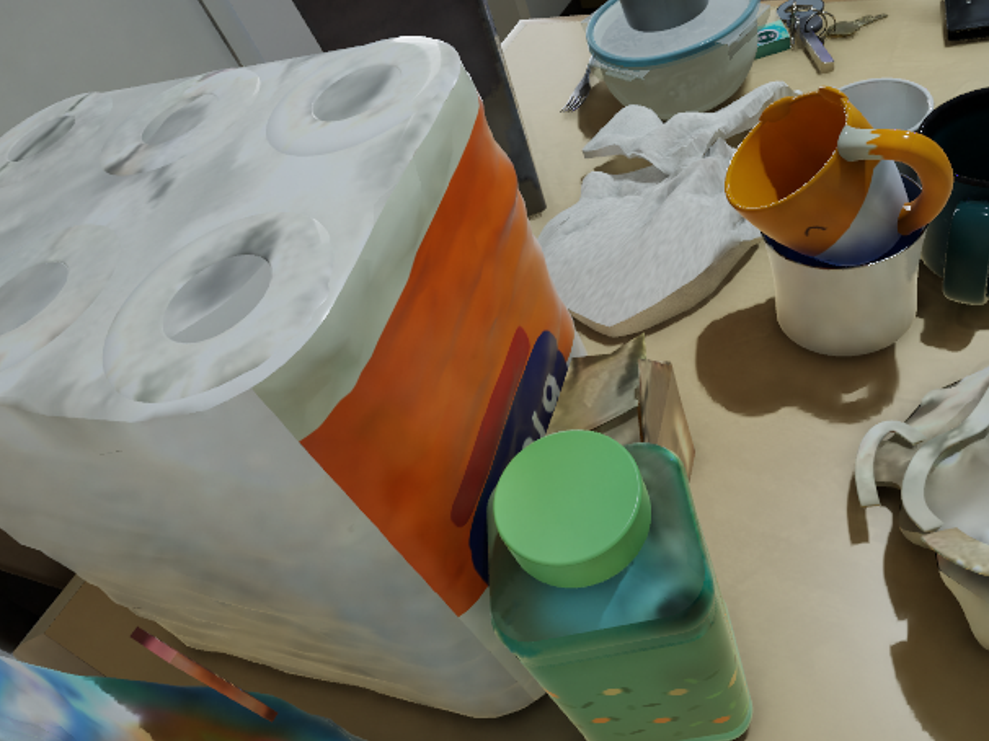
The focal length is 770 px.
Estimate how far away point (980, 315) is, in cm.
50.3
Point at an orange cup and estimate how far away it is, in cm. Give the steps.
Pixel: (833, 217)
Edges: (749, 133), (921, 226)
Apparent size = √((921 - 749)² + (226 - 133)²) = 196 px
Real size ≈ 11.6 cm
Depth = focal length · real size / apparent size = 770 · 11.6 / 196 = 45.6 cm
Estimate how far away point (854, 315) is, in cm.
48.6
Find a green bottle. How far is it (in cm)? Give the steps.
Pixel: (660, 611)
Edges: (504, 644), (717, 580)
Apparent size = √((717 - 504)² + (644 - 580)²) = 222 px
Real size ≈ 8.4 cm
Depth = focal length · real size / apparent size = 770 · 8.4 / 222 = 29.1 cm
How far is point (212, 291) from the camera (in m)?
0.270
